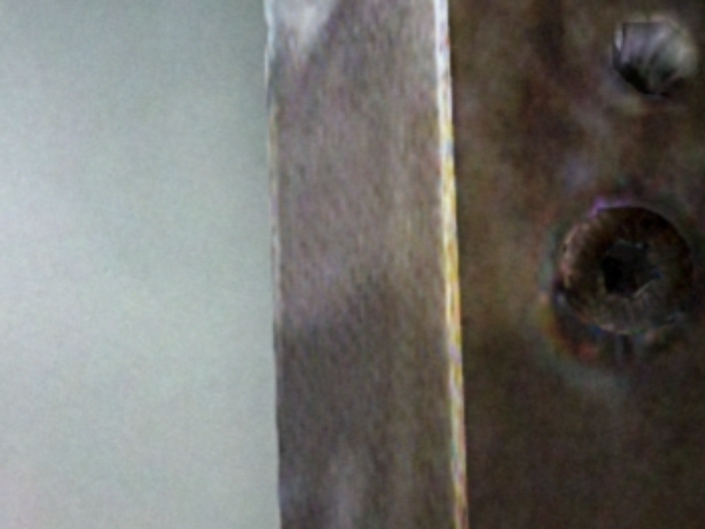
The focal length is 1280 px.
> Camera-to-point at 511,17 range?
10.9 centimeters
> depth of the point at 63,270 relative to the point at 501,505, how much more
5.7 centimeters
> I need the actual distance from the point at 491,397 to the point at 63,270, not the on-screen one.
7.4 centimeters
> How far does the point at 258,318 lie from the point of view of this shot?
15.5 centimeters
> Judge whether the point at 89,180 lies more than 21 centimeters away from the camera. (Y/N)
N
> Give the depth of the point at 491,397 relative to the camera.
10.4 centimeters
> How far does the camera sit from the point at 364,417?
11.2 centimeters
